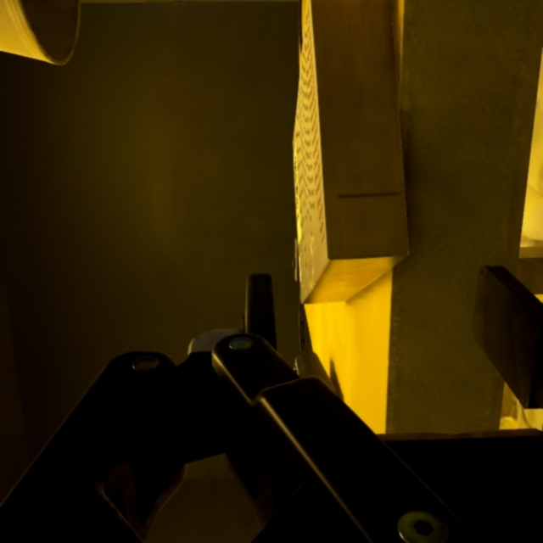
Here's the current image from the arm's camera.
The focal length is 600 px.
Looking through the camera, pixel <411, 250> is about 228 mm away.
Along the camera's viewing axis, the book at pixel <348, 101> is 211 mm out.
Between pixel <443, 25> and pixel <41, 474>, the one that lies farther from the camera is pixel <443, 25>.
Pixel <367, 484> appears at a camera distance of 77 mm.
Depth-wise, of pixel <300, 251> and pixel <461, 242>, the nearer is pixel <461, 242>.
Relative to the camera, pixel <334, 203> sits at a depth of 205 mm.
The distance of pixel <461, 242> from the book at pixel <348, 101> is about 69 mm.
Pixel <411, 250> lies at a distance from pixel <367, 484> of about 161 mm.
